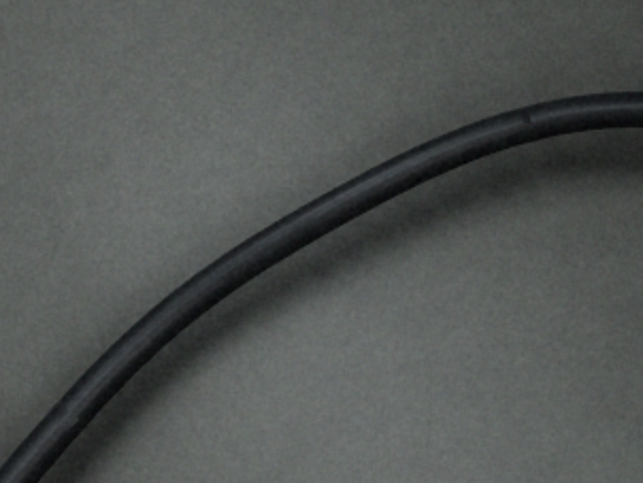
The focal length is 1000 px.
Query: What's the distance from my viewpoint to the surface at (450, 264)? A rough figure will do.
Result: 14 cm
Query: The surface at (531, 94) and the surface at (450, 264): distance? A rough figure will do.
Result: 3 cm
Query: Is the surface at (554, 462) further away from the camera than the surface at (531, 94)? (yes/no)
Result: no
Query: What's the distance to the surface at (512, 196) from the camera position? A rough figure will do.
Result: 14 cm
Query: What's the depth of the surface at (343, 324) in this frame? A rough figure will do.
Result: 14 cm
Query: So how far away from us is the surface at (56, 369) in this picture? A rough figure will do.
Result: 14 cm
